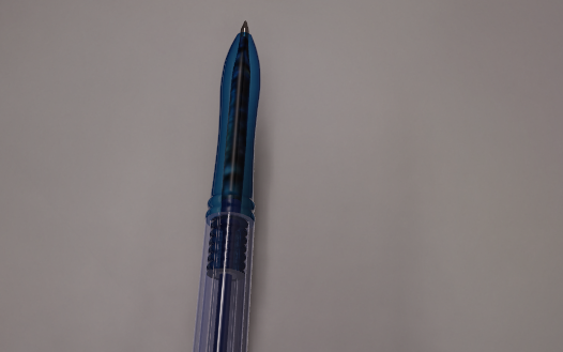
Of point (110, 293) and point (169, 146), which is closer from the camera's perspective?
point (110, 293)

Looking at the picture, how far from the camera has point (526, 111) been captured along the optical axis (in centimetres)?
18.1

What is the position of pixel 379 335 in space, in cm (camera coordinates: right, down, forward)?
(2.4, 3.9, 14.3)

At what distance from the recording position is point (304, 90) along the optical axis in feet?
0.602

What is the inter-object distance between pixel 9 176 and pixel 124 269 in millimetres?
47

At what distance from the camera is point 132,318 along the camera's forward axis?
144mm

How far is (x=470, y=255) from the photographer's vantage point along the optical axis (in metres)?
0.156

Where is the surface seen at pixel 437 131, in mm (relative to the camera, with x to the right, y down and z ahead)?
(47, -13, 177)

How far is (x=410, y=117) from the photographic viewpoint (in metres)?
0.179

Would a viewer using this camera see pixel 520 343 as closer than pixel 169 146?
Yes

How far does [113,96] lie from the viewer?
0.180 metres

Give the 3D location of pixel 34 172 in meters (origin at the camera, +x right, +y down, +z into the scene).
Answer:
(-0.071, -0.001, 0.165)

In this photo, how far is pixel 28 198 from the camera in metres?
0.161

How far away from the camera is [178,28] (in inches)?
7.73

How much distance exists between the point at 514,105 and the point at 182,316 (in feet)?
0.389

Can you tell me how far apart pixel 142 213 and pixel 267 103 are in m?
0.052

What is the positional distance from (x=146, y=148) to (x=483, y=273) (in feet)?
0.329

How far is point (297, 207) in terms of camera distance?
0.530 feet

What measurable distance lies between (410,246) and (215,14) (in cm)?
10.4

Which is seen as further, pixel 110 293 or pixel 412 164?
pixel 412 164
